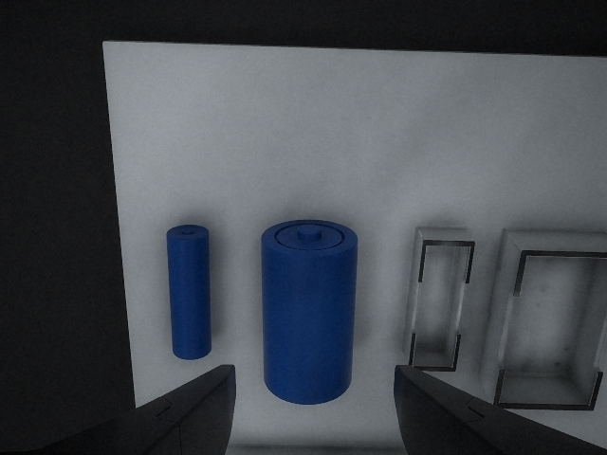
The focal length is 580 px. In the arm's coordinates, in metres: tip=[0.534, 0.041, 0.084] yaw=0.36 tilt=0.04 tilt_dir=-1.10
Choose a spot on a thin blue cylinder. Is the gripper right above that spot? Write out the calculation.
Thin blue cylinder: at (190, 242)
Where the gripper would land: (313, 328)
Offset right in the picture ≈ -0.042 m
Offset up in the picture ≈ 0.023 m
Picture right, in the arm's axes = (cos(yaw), sin(yaw)) = (cos(0.36), sin(0.36)) = (0.936, 0.352)
Picture up, in the arm's axes = (-sin(yaw), cos(yaw)) = (-0.352, 0.936)
Move = offset right × picture right + offset up × picture up = -0.042 × (0.936, 0.352) + 0.023 × (-0.352, 0.936) = (-0.047, 0.007) m
Goal = tip + move = (0.534, 0.041) + (-0.047, 0.007) = (0.487, 0.048) m
Length of the move = √((-0.047)² + 0.007²) = 0.048 m
Lined up (within 0.02 m)? 0.048 ≥ 0.02, so no
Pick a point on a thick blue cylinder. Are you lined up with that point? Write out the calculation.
Thick blue cylinder: at (320, 263)
Where the gripper would land: (313, 328)
Offset right in the picture ≈ 0.001 m
Offset up in the picture ≈ 0.023 m
Picture right, in the arm's axes = (cos(yaw), sin(yaw)) = (cos(0.36), sin(0.36)) = (0.936, 0.352)
Picture up, in the arm's axes = (-sin(yaw), cos(yaw)) = (-0.352, 0.936)
Move = offset right × picture right + offset up × picture up = 0.001 × (0.936, 0.352) + 0.023 × (-0.352, 0.936) = (-0.007, 0.022) m
Goal = tip + move = (0.534, 0.041) + (-0.007, 0.022) = (0.527, 0.063) m
Length of the move = √((-0.007)² + 0.022²) = 0.023 m
Lined up (within 0.02 m)? 0.023 ≥ 0.02, so no
